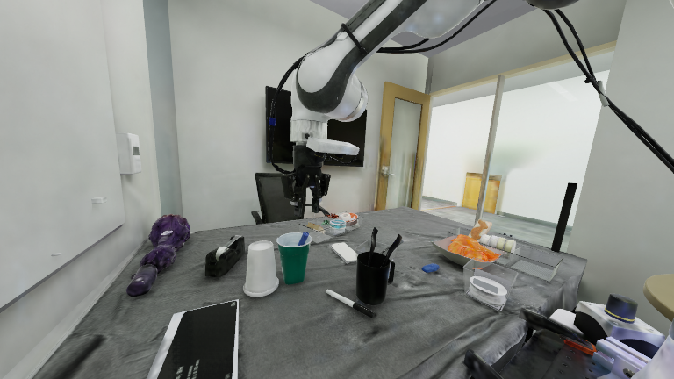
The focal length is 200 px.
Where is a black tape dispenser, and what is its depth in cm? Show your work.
Position in the image: (214, 261)
Endpoints: (205, 271), (244, 244)
Apparent size = √((244 - 205)² + (271 - 244)²) = 47 px
Physical size ≈ 14.5 cm
Depth = focal length · physical size / apparent size = 200 · 14.5 / 47 = 61.7 cm
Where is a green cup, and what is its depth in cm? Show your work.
Position in the image: (297, 266)
Endpoints: (292, 232), (301, 282)
Apparent size = √((301 - 292)² + (282 - 232)²) = 51 px
Physical size ≈ 14.2 cm
Depth = focal length · physical size / apparent size = 200 · 14.2 / 51 = 55.7 cm
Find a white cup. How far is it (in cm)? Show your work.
Position in the image: (267, 277)
Endpoints: (246, 267), (276, 270)
Apparent size = √((276 - 246)² + (270 - 267)²) = 30 px
Physical size ≈ 7.4 cm
Depth = focal length · physical size / apparent size = 200 · 7.4 / 30 = 49.3 cm
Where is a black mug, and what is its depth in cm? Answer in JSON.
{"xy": [367, 292], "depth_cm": 47.4}
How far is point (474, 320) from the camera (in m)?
0.450
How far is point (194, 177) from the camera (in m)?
1.828
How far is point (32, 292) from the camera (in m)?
0.319
